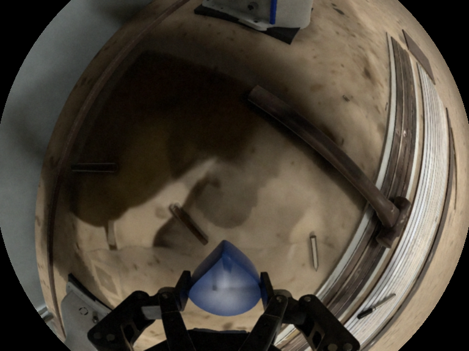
Input: Determine whether the brown hammer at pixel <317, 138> is positioned to the right of the gripper in the frame. True or false?
Output: true
Input: After going 4 centimeters forward, am I still short of the brown-grey bar at pixel <399, 188>? True or false?
Output: true
Input: How far left or right should I steer the arm to line up with the whitish slat at pixel <405, 245>? Tell me briefly.
Output: Something like 40.1 centimeters to the right.
Input: How should I move — left/right, up/down — so the gripper aims at the brown-grey bar at pixel <399, 188>? Tell me briefly.
Output: Shift it 33.1 centimeters to the right and 7.2 centimeters up.
